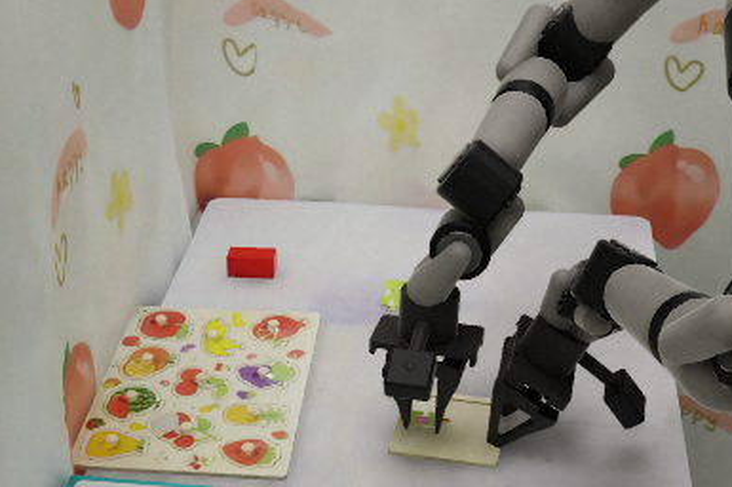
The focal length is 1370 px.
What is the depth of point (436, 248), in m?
1.260
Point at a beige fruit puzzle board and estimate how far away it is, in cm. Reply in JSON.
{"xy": [206, 406], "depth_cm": 138.8}
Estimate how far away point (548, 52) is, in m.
1.445
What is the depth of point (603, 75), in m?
1.464
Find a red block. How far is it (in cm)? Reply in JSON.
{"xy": [253, 267], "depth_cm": 162.1}
